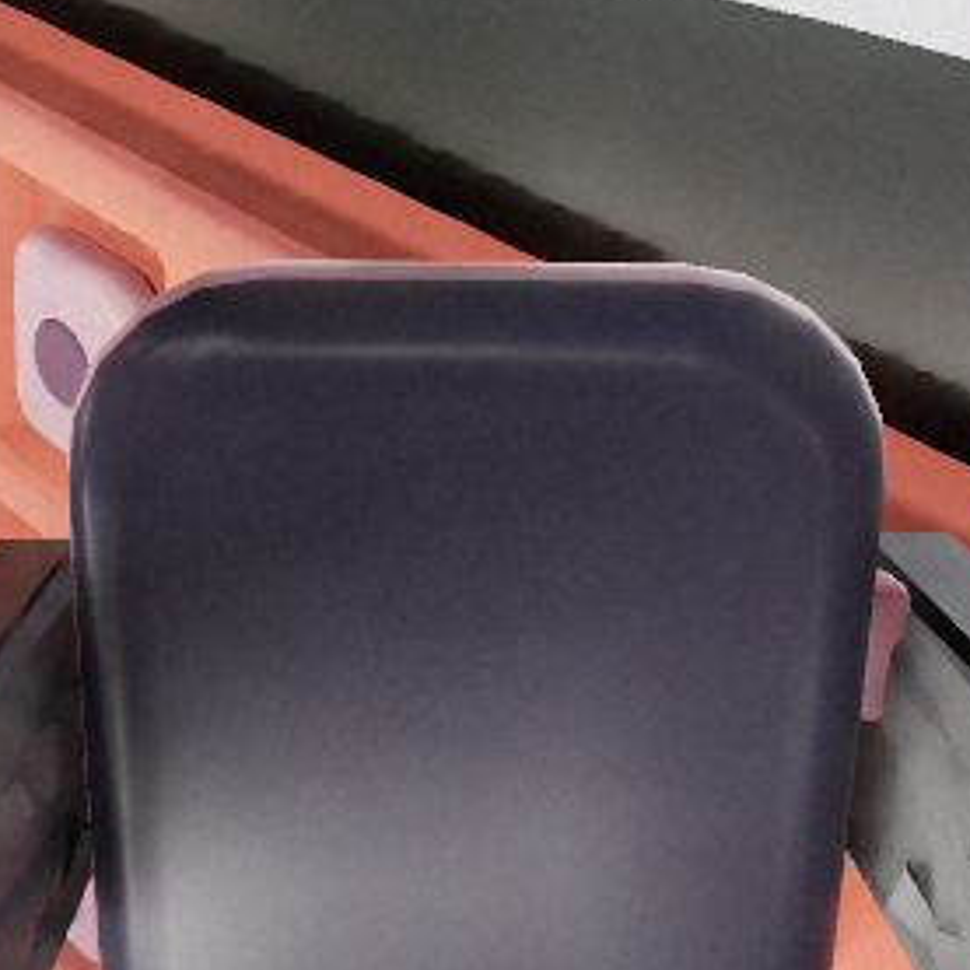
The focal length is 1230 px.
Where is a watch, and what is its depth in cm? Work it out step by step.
Location: (639, 635)
Endpoints: (77, 661), (888, 661)
Size in the image = 888 − 77 = 811 px
Real size ≈ 3.7 cm
Distance = focal length × real size / size in the image = 1230 × 3.7 / 811 = 5.6 cm
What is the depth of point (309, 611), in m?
0.05
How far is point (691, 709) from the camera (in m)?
0.06
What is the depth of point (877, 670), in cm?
5.9
